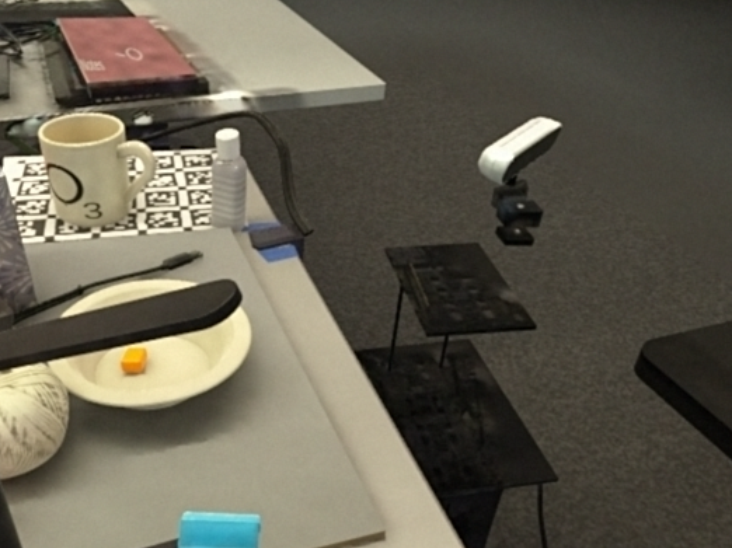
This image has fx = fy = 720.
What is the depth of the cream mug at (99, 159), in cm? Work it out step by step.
Real size ≈ 12.2 cm
Opposite edges: (89, 113), (113, 222)
Apparent size = sqrt((113 - 89)^2 + (222 - 113)^2) = 112 px
Distance from the camera = focal length * real size / apparent size = 720 * 12.2 / 112 = 78.4 cm
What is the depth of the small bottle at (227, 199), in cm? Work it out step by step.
Real size ≈ 7.1 cm
Opposite edges: (227, 226), (229, 159)
Apparent size = sqrt((229 - 227)^2 + (226 - 159)^2) = 67 px
Distance from the camera = focal length * real size / apparent size = 720 * 7.1 / 67 = 76.3 cm
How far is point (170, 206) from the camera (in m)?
0.81
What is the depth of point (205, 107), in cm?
107.9
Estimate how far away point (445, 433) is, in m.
0.98
